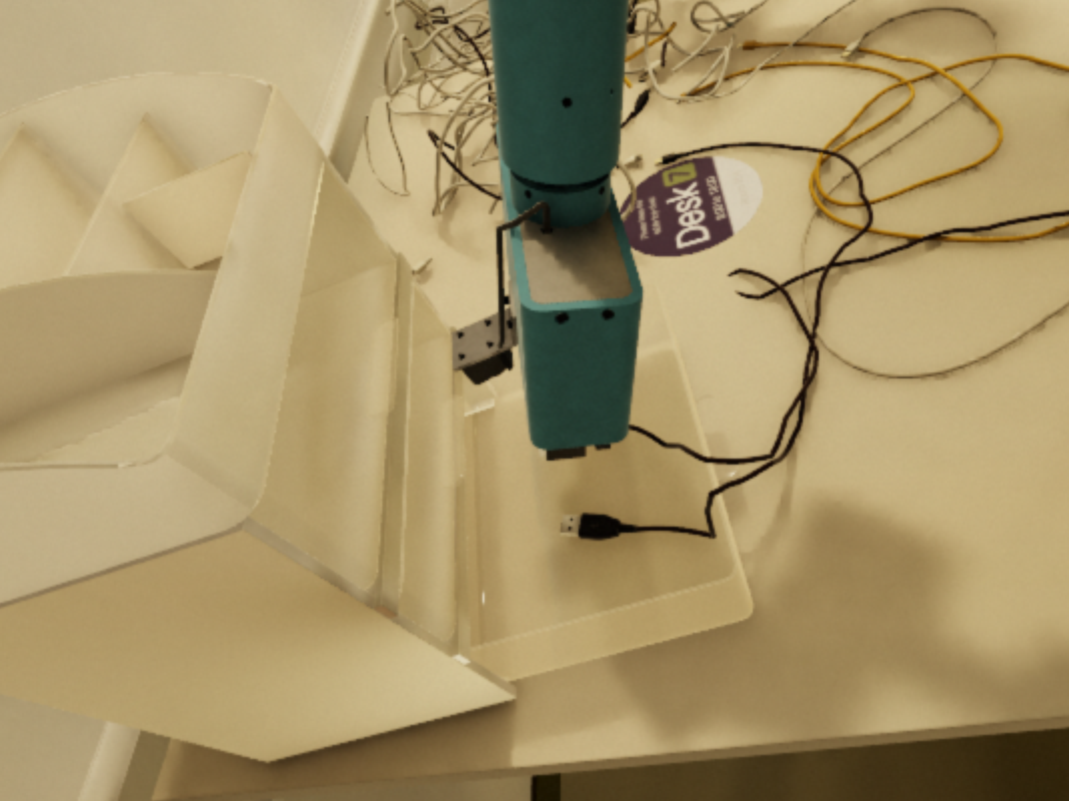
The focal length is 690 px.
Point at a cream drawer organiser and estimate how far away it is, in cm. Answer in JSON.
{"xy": [53, 427], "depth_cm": 28.2}
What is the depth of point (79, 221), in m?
0.335
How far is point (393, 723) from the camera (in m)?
0.389
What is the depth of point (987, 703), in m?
0.315
